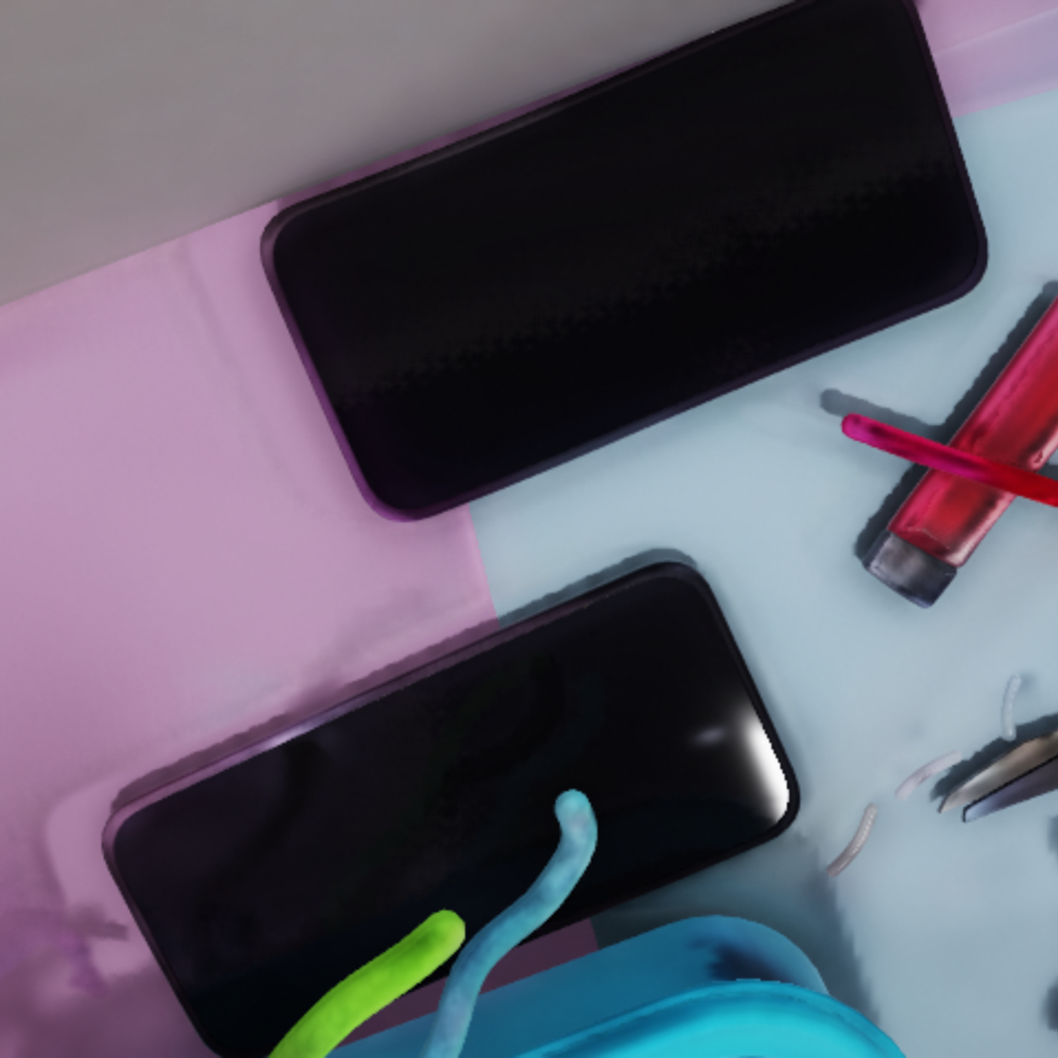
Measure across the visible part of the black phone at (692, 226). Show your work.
Actual span: about 16.9 cm
Edge pixels: (311, 382), (952, 120)
Span in pixels = sqrt((952 - 311)^2 + (382 - 120)^2) = 692 px
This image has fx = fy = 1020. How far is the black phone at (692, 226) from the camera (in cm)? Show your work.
Distance from the camera = focal length * actual span / span in pixels = 1020 * 16.9 / 692 = 24.9 cm
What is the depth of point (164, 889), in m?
0.26
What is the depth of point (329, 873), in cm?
26.5
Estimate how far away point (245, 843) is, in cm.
26.3
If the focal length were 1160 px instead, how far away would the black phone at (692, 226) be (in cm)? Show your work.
Distance from the camera = focal length * actual span / span in pixels = 1160 * 16.9 / 692 = 28.3 cm
